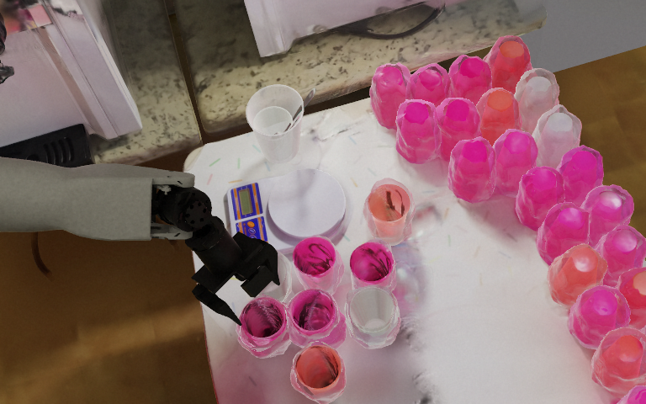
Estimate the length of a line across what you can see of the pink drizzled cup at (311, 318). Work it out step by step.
Actual span ≈ 8.5 cm
Opposite edges: (298, 292), (321, 338)
Apparent span = √((321 − 298)² + (338 − 292)²) = 51 px
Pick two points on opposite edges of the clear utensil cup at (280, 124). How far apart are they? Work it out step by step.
Actual span ≈ 9.9 cm
Opposite edges: (247, 119), (300, 127)
Apparent span = √((300 − 247)² + (127 − 119)²) = 54 px
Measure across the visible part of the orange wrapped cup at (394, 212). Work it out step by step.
Actual span ≈ 9.1 cm
Opposite edges: (365, 201), (412, 220)
Apparent span = √((412 − 365)² + (220 − 201)²) = 51 px
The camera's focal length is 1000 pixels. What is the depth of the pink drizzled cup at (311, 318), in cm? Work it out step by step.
Distance from the camera = focal length × actual span / apparent span = 1000 × 8.5 / 51 = 166.7 cm
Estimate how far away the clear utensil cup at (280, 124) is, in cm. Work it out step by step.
Distance from the camera = focal length × actual span / apparent span = 1000 × 9.9 / 54 = 183.3 cm
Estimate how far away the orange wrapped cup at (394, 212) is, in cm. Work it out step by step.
Distance from the camera = focal length × actual span / apparent span = 1000 × 9.1 / 51 = 178.4 cm
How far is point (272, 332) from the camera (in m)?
1.760
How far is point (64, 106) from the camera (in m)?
1.850
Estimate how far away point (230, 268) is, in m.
1.474
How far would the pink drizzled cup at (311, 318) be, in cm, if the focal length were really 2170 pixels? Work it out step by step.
Distance from the camera = focal length × actual span / apparent span = 2170 × 8.5 / 51 = 361.7 cm
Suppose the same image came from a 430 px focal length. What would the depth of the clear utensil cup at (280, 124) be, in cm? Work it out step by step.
Distance from the camera = focal length × actual span / apparent span = 430 × 9.9 / 54 = 78.8 cm
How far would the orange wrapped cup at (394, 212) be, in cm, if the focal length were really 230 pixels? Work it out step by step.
Distance from the camera = focal length × actual span / apparent span = 230 × 9.1 / 51 = 41.0 cm
